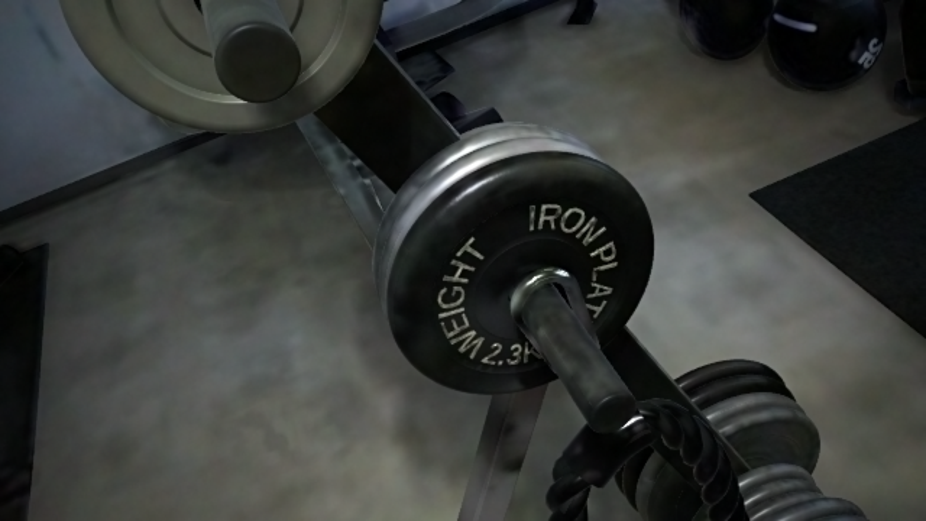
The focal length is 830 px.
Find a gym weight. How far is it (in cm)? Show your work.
Location: (598, 213)
Edges: (400, 351), (637, 193)
Span in the image = sqrt((637 - 400)**2 + (351 - 193)**2) = 285 px
True span ~ 16.0 cm
Distance = focal length * true span / span in the image = 830 * 16.0 / 285 = 46.6 cm
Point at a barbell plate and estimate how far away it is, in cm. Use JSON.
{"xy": [754, 500], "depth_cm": 73.1}
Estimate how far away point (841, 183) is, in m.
1.693
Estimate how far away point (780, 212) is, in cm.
167.2
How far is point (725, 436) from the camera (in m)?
0.809
